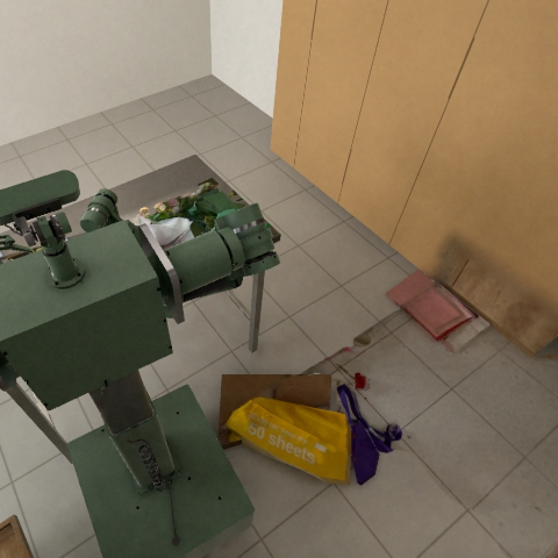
How far from the purple ribbon at (365, 465) is the yellow bag at (324, 459)?
[A] 42 cm
[B] 21 cm

[B] 21 cm

Edge to edge, how wide is the yellow bag?
[A] 27 cm
[B] 16 cm

[A] 27 cm

Can u tell how long the yellow bag is
[A] 98 cm
[B] 57 cm

[B] 57 cm

